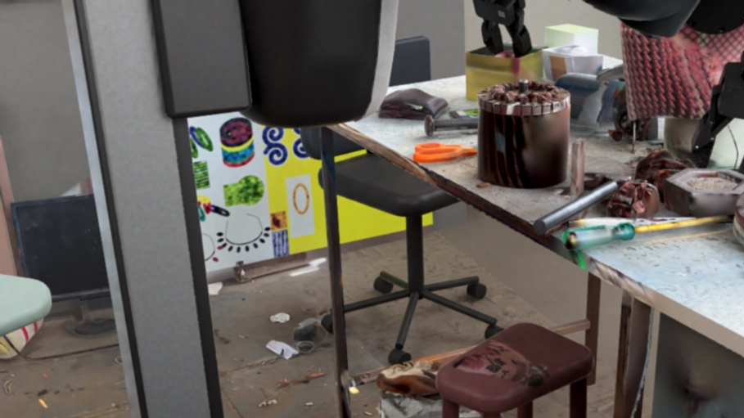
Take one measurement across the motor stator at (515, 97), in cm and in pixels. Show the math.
Real size ≈ 13.2 cm
Edges: (477, 97), (569, 97)
Size in the image = 569 − 477 = 92 px
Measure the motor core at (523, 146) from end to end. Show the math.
Real size ≈ 13.3 cm
Edges: (477, 146), (568, 146)
Size in the image = 568 − 477 = 91 px
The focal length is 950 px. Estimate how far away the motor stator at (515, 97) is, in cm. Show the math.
Distance from the camera = focal length × real size ÷ size in the image = 950 × 13.2 ÷ 92 = 136.3 cm
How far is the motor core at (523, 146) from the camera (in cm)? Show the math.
Distance from the camera = focal length × real size ÷ size in the image = 950 × 13.3 ÷ 91 = 138.8 cm
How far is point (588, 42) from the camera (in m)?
1.840
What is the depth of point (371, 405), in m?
2.396
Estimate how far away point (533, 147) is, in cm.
134.9
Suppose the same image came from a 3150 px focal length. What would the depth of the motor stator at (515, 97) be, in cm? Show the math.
Distance from the camera = focal length × real size ÷ size in the image = 3150 × 13.2 ÷ 92 = 452.0 cm
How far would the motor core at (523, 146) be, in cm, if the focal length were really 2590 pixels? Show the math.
Distance from the camera = focal length × real size ÷ size in the image = 2590 × 13.3 ÷ 91 = 378.5 cm
